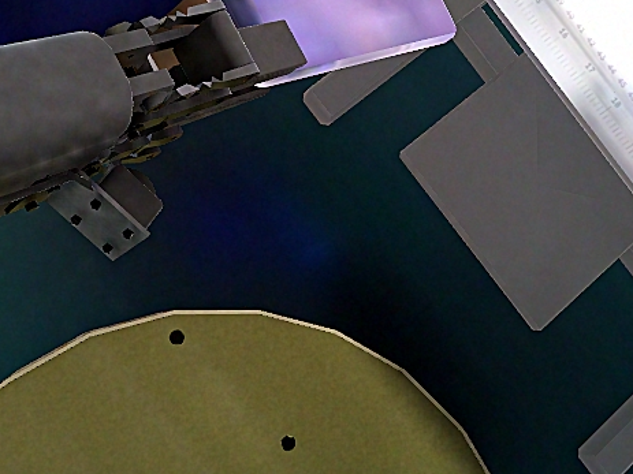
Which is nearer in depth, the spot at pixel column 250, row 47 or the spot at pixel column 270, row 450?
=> spot at pixel column 250, row 47
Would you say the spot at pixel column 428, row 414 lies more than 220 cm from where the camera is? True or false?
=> False.
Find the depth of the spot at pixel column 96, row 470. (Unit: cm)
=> 80.6
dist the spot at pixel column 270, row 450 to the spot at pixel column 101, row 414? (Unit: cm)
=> 14.3
